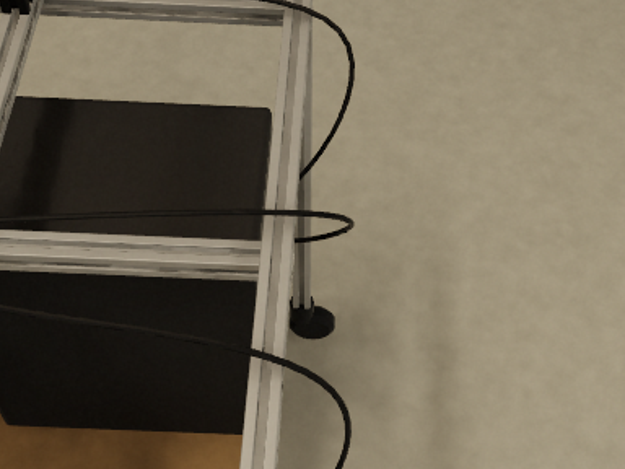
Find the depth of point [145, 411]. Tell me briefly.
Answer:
About 0.987 metres from the camera.
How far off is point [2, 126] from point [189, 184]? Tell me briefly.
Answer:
Roughly 0.146 metres.
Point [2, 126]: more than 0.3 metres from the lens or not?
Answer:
yes
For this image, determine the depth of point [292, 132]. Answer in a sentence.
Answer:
Its depth is about 0.734 metres.
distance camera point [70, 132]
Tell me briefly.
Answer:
0.849 metres.
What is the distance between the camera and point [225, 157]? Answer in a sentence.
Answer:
I'd estimate 0.836 metres.
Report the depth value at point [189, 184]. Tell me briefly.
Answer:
0.820 metres from the camera.
